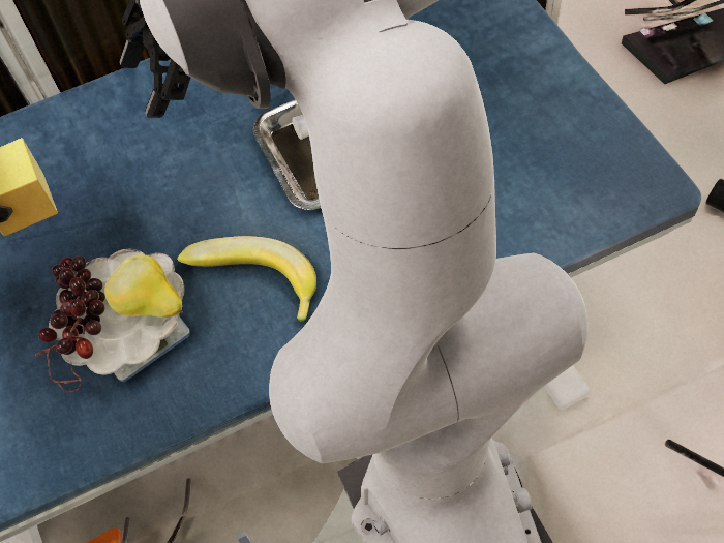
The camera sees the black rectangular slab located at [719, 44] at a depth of 224.1 centimeters.
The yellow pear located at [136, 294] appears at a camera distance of 107.1 centimeters.
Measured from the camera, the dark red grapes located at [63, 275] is 110.5 centimeters away.
